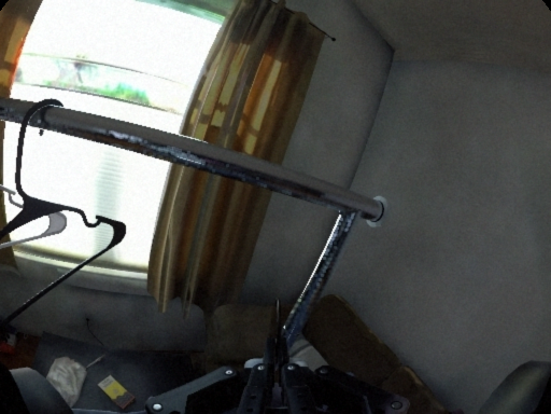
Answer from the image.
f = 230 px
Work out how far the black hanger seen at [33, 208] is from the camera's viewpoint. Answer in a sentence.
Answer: The z-distance from the camera to the black hanger seen at [33, 208] is 14.6 centimeters.
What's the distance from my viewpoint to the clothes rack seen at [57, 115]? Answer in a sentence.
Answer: The camera is separated from the clothes rack seen at [57, 115] by 12.7 centimeters.
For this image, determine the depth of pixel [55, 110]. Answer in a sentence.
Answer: Pixel [55, 110] lies at roughly 12.6 centimeters from the camera.
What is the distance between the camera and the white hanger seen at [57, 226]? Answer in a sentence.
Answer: Along the camera's viewing axis, the white hanger seen at [57, 226] is 28.9 centimeters out.
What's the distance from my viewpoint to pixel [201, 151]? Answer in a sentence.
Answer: Along the camera's viewing axis, pixel [201, 151] is 17.6 centimeters out.
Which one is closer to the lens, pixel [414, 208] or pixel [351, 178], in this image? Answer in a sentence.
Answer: Measured from the camera, the closer of pixel [414, 208] and pixel [351, 178] is pixel [414, 208].
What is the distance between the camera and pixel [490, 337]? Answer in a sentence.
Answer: In this image, the depth of pixel [490, 337] is roughly 69.1 centimeters.
